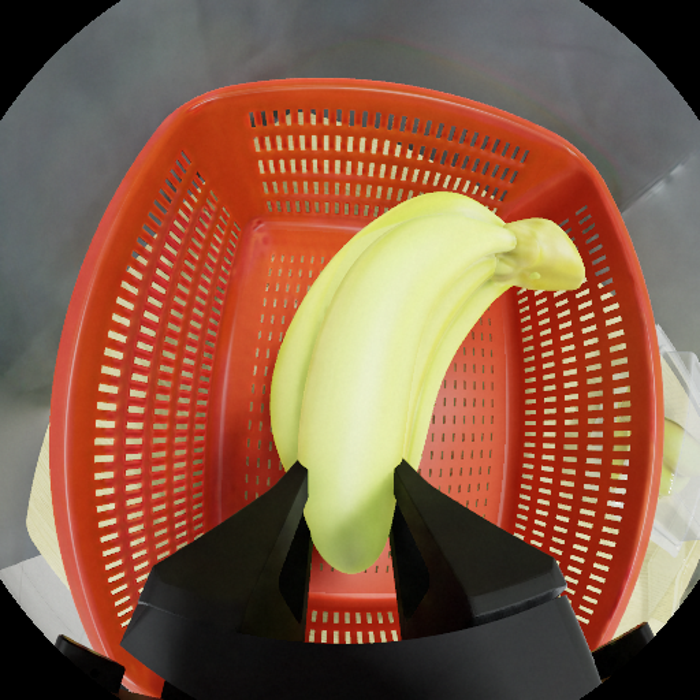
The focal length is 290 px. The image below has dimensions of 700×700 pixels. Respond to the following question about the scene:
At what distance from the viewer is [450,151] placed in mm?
137

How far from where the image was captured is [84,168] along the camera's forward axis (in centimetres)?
10.3

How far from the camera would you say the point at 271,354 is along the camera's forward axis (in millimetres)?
182

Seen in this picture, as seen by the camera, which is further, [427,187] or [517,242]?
[427,187]

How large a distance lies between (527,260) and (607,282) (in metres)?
0.241

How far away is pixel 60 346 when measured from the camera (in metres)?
0.071

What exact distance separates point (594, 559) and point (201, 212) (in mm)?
293

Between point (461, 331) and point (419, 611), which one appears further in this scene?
point (461, 331)

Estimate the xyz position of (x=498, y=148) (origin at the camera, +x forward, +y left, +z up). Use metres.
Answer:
(0.128, -0.089, 0.121)

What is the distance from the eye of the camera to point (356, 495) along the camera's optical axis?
7.6 cm

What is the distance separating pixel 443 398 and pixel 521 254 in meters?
0.107

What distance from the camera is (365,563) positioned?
78mm

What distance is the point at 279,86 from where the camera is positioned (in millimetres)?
105

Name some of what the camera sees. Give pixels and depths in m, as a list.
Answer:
- red plastic basket (562, 181): 0.129 m

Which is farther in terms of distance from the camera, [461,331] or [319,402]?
[461,331]

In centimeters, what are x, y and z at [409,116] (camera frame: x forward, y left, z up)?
(12.0, -3.3, 12.8)

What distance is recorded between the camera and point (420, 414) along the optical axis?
13.4 cm

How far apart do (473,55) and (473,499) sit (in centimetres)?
33.2
